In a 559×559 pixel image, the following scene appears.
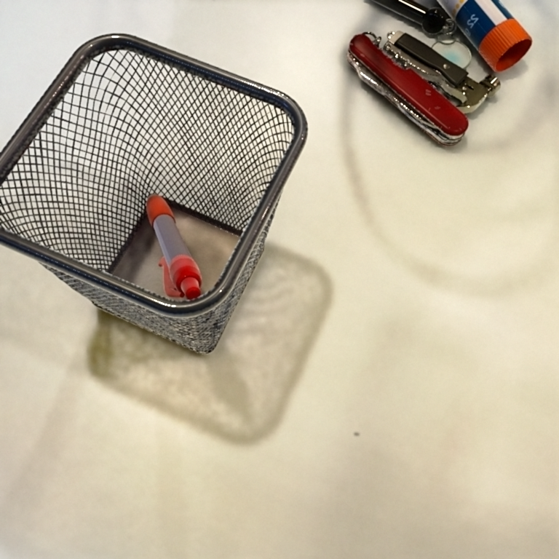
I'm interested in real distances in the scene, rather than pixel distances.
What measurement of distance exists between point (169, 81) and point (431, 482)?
27.0 cm

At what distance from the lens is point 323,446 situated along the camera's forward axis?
29.6cm

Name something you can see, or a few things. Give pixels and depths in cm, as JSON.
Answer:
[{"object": "gray pen holder", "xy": [183, 320], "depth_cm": 23.7}, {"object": "black rod", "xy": [437, 17], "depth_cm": 38.2}, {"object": "red pocket knife", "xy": [399, 89], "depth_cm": 35.8}, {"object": "orange capped glue stick", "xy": [483, 22], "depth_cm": 36.9}]

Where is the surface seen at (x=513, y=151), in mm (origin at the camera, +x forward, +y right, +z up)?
(363, 138, 75)

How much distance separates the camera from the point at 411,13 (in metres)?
0.388

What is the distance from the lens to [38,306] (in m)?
0.318

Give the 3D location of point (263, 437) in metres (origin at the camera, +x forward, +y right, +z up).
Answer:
(0.297, -0.008, -0.076)

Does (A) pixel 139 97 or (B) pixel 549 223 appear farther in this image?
(A) pixel 139 97

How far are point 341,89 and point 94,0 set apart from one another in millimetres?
170

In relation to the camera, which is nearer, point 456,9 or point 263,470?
point 263,470

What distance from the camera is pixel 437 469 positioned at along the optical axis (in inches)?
11.58

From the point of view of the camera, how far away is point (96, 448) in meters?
0.293

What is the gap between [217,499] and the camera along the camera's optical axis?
0.286 metres

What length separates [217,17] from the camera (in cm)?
39.3

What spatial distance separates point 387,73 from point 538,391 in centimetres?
19.6

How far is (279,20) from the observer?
1.293ft

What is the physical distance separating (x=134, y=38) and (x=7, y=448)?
0.640 feet

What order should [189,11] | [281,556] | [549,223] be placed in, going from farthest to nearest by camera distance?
[189,11] → [549,223] → [281,556]
